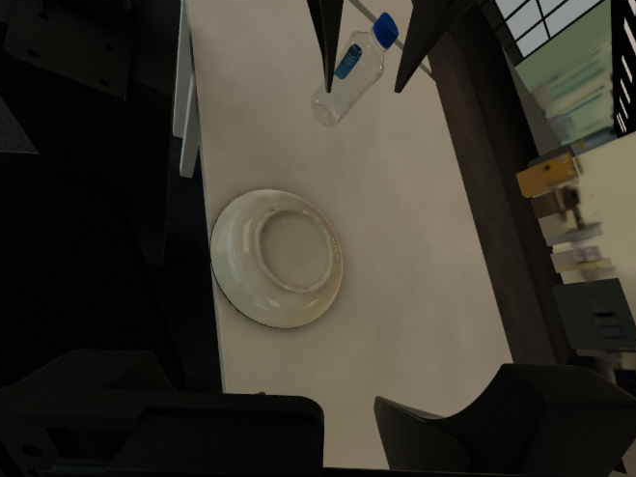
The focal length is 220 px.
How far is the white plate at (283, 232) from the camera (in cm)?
26.3
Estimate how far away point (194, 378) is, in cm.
82.2
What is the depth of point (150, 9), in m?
0.238
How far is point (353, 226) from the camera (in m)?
0.380
